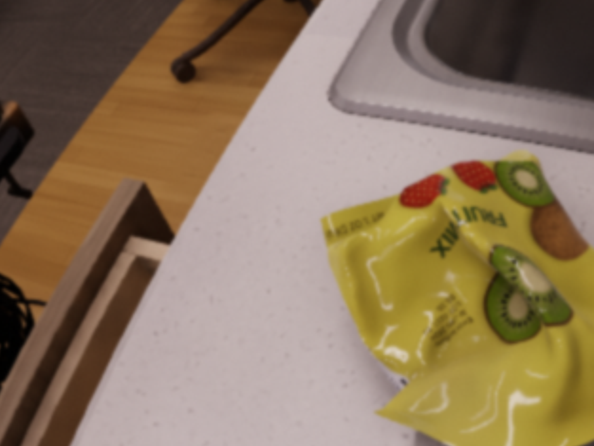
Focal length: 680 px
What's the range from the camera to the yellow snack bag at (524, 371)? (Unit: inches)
Its depth is about 8.3 inches.

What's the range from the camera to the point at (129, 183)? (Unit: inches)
Its depth is about 17.7 inches.

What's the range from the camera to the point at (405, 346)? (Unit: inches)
Its depth is about 10.2 inches.

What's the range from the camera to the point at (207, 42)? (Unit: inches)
Its depth is about 69.2 inches.

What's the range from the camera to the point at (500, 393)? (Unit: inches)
Its depth is about 8.3 inches.

